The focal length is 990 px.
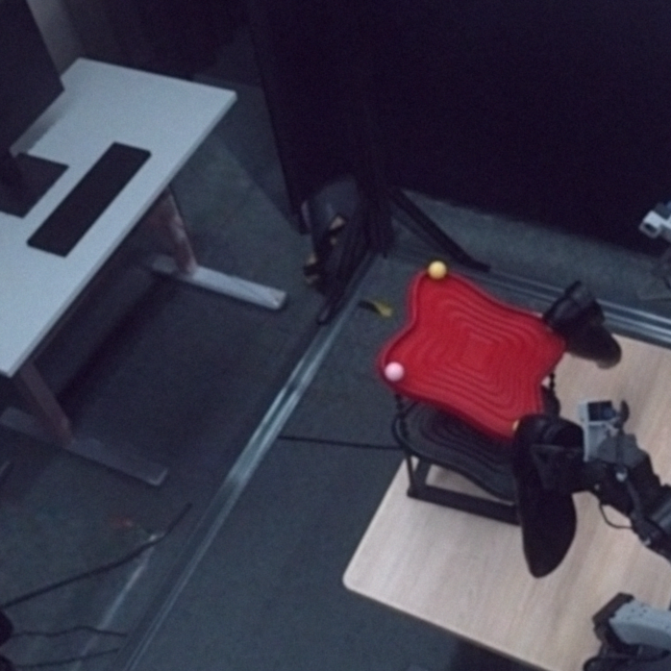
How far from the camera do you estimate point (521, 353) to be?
184.2 centimetres

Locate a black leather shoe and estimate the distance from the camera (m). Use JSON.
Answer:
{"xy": [589, 338], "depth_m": 1.899}

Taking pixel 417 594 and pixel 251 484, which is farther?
pixel 251 484

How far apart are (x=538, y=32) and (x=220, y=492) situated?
1613mm

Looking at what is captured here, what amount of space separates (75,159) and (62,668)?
1418 mm

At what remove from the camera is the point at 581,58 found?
2829 millimetres

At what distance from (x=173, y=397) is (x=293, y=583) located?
31.18 inches

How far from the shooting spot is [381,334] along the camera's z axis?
3245mm

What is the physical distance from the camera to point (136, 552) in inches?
111.84

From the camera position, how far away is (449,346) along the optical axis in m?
1.810

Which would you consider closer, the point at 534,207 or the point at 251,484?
the point at 251,484

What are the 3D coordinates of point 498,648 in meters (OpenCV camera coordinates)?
(0.306, 0.588, 1.828)

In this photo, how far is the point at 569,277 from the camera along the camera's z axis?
3286mm

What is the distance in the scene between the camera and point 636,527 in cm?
135.8

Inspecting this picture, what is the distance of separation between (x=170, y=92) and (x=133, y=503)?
1230 mm

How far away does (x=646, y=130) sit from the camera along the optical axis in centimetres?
288.1

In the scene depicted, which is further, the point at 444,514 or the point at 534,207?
the point at 534,207

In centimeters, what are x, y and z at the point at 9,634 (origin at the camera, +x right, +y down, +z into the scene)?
(-84.8, 77.8, 254.8)
